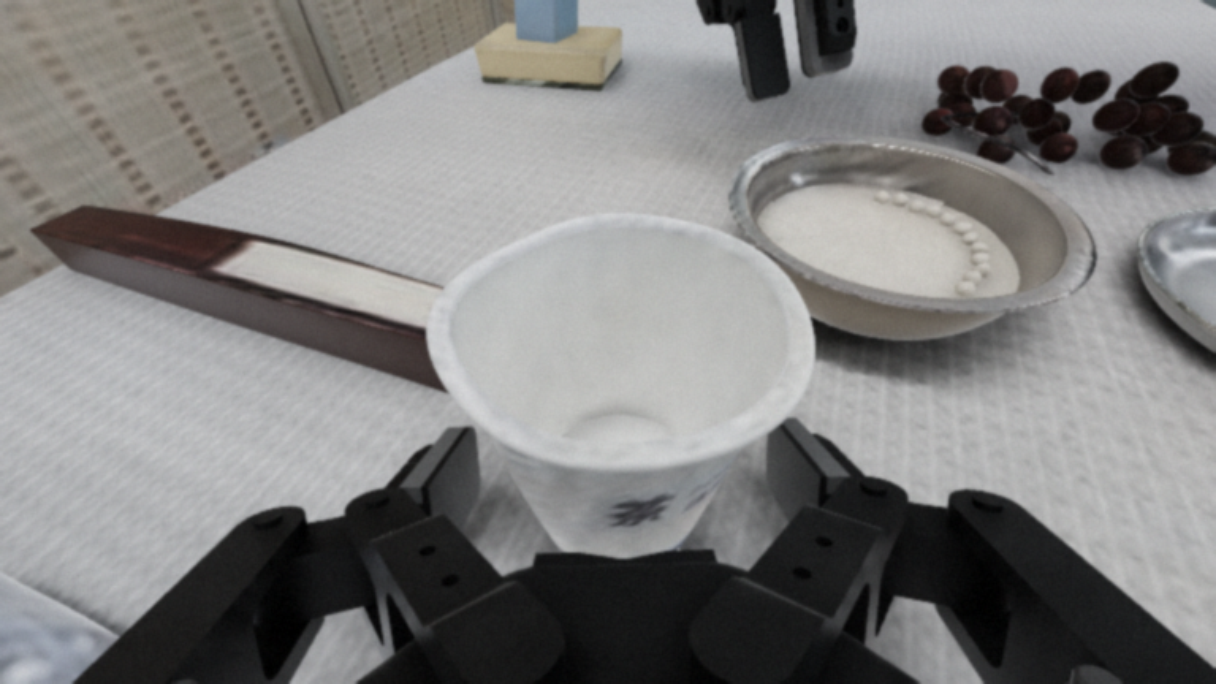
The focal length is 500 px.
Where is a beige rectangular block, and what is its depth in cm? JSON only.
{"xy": [589, 62], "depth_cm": 40.3}
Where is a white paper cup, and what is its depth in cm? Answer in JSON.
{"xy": [608, 423], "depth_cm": 17.6}
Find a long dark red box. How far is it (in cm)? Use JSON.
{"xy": [167, 263], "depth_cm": 21.1}
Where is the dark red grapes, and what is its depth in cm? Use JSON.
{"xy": [1058, 86], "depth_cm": 29.9}
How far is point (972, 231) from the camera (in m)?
0.227
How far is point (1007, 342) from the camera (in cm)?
20.3
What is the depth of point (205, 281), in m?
0.203
